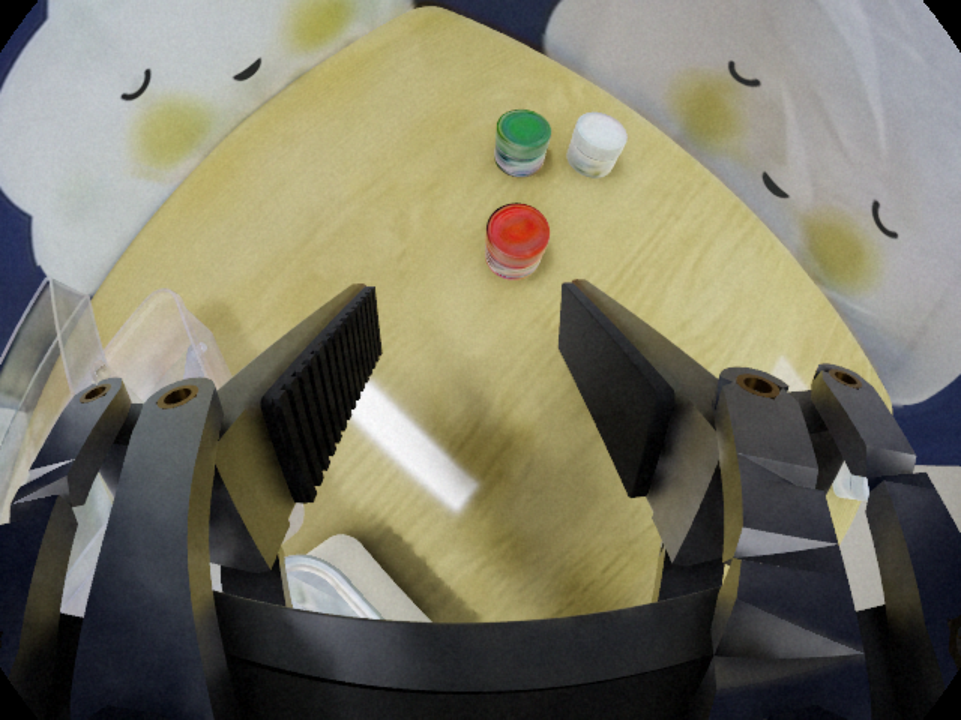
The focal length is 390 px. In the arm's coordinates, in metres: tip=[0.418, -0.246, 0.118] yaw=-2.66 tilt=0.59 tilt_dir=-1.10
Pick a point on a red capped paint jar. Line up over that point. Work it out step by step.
Red capped paint jar: at (514, 275)
Where the gripper would land: (470, 365)
Offset right in the picture: about 0.025 m
Offset up in the picture: about 0.049 m
Picture right, in the arm's axes = (cos(yaw), sin(yaw)) = (cos(-2.66), sin(-2.66)) = (-0.886, -0.463)
Picture up, in the arm's axes = (-sin(yaw), cos(yaw)) = (0.463, -0.886)
Move = offset right * picture right + offset up * picture up = 0.025 * (-0.886, -0.463) + 0.049 * (0.463, -0.886) = (0.001, -0.055) m
Target = tip + move = (0.418, -0.246) + (0.001, -0.055) = (0.419, -0.301) m
Distance to move = sqrt(0.001^2 + (-0.055)^2) = 0.055 m
Lined up to begin with (within 0.02 m)? 0.055 >= 0.02, so no
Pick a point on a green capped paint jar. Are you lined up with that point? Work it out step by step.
Green capped paint jar: at (515, 170)
Where the gripper would land: (470, 365)
Offset right in the picture: about 0.030 m
Offset up in the picture: about 0.122 m
Picture right, in the arm's axes = (cos(yaw), sin(yaw)) = (cos(-2.66), sin(-2.66)) = (-0.886, -0.463)
Picture up, in the arm's axes = (-sin(yaw), cos(yaw)) = (0.463, -0.886)
Move = offset right * picture right + offset up * picture up = 0.030 * (-0.886, -0.463) + 0.122 * (0.463, -0.886) = (0.030, -0.122) m
Target = tip + move = (0.418, -0.246) + (0.030, -0.122) = (0.448, -0.368) m
Distance to move = sqrt(0.030^2 + (-0.122)^2) = 0.126 m
Lined up (within 0.02 m)? 0.126 >= 0.02, so no
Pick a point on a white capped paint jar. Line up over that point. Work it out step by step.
White capped paint jar: at (598, 167)
Where the gripper would land: (470, 365)
Offset right in the picture: about 0.084 m
Offset up in the picture: about 0.124 m
Picture right, in the arm's axes = (cos(yaw), sin(yaw)) = (cos(-2.66), sin(-2.66)) = (-0.886, -0.463)
Picture up, in the arm's axes = (-sin(yaw), cos(yaw)) = (0.463, -0.886)
Move = offset right * picture right + offset up * picture up = 0.084 * (-0.886, -0.463) + 0.124 * (0.463, -0.886) = (-0.017, -0.149) m
Target = tip + move = (0.418, -0.246) + (-0.017, -0.149) = (0.401, -0.395) m
Distance to move = sqrt((-0.017)^2 + (-0.149)^2) = 0.150 m
Lined up to begin with (within 0.02 m)? 0.150 >= 0.02, so no
